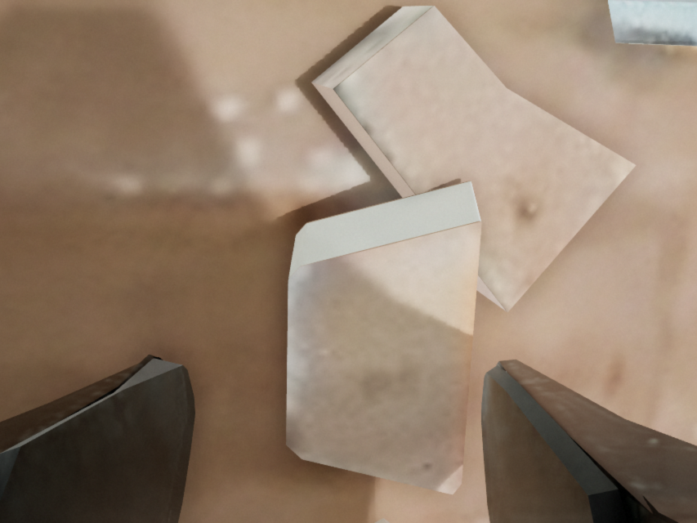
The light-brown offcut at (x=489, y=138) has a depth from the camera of 122 mm.
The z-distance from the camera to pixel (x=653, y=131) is 144 mm.
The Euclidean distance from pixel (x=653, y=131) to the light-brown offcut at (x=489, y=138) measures 39 mm.
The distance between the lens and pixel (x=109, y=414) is 86 mm.
